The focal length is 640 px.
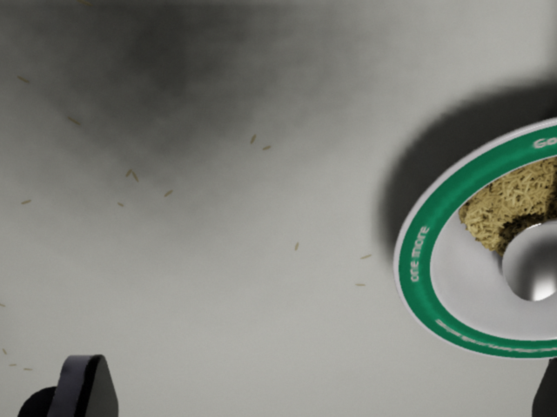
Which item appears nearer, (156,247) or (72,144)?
(72,144)

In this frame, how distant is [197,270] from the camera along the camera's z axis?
1.311 feet

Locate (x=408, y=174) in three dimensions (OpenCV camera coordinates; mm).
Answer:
(70, -19, 347)

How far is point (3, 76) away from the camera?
12.47 inches

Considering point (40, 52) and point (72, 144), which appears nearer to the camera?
point (40, 52)

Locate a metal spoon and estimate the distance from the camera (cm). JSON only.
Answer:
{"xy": [526, 265], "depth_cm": 35.8}

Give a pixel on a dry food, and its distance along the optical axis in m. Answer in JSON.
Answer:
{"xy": [518, 182], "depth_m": 0.313}

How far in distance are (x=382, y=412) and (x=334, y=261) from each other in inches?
6.57

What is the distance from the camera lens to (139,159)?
34.6 cm

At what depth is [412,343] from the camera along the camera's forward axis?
439 millimetres

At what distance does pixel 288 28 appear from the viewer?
296mm

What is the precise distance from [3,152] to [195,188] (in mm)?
104

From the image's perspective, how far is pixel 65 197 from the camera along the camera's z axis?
0.365 metres

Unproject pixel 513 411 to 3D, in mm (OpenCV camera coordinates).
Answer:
(179, 155, 487)

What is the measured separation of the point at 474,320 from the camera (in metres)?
0.355

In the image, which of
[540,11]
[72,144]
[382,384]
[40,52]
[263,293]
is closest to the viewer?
[540,11]

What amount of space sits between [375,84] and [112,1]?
12.8cm

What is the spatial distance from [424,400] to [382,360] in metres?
0.060

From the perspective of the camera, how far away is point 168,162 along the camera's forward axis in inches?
13.66
